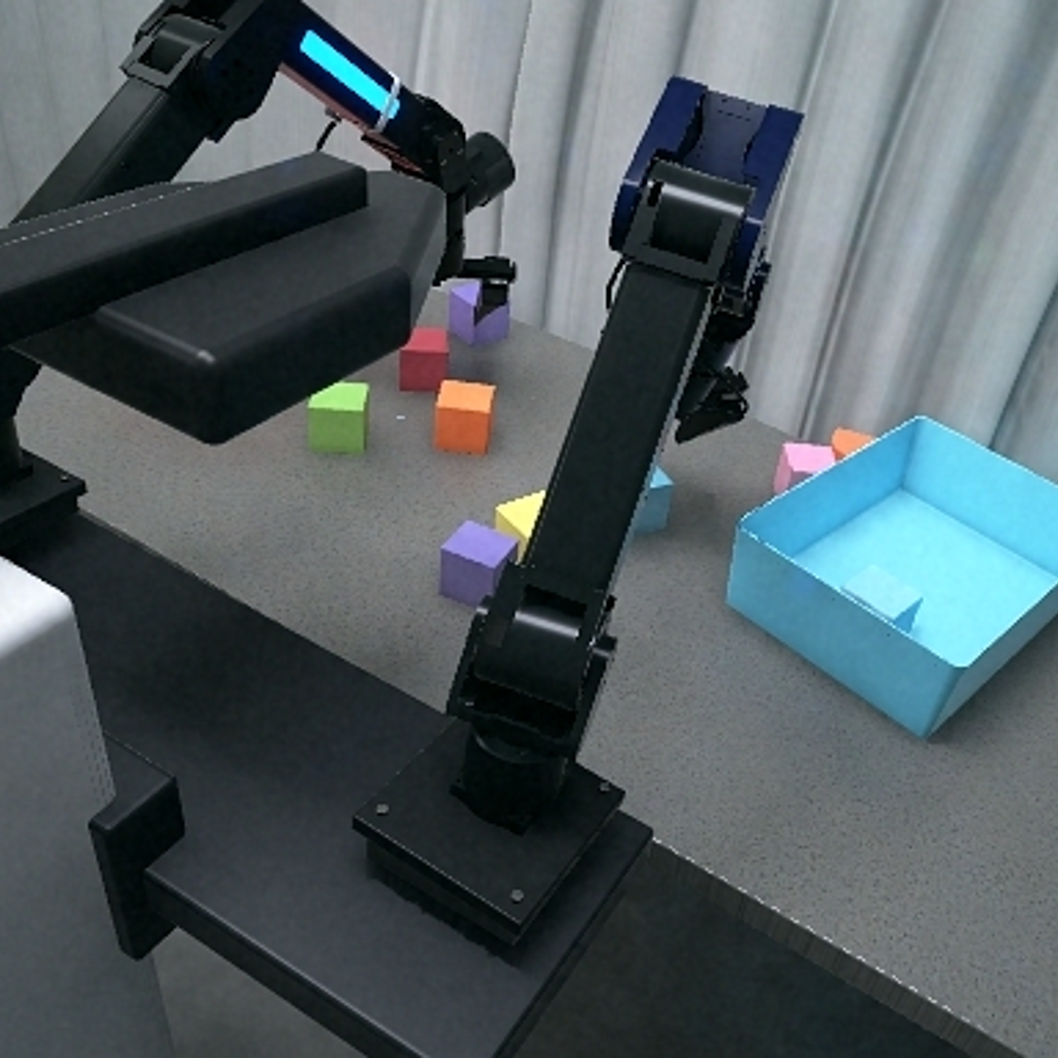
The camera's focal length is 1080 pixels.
Estimate the true distance between the orange block at (x=461, y=428) and the blue bin at (x=968, y=533). In mm, please. -> 573 millimetres
Could you tell me whether the orange block at (x=461, y=428) would fit into a gap 30 millimetres wide? Answer yes or no. -> no
Range to the orange block at (x=461, y=428)? In mm, please. -> 1178 millimetres
